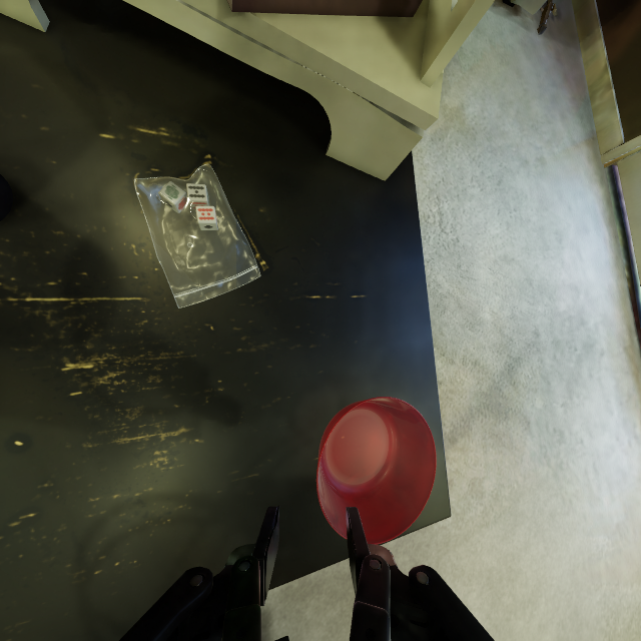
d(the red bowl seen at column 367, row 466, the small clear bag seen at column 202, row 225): 29 cm
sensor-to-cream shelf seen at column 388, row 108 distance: 22 cm
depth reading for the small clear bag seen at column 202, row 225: 21 cm
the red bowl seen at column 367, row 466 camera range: 25 cm
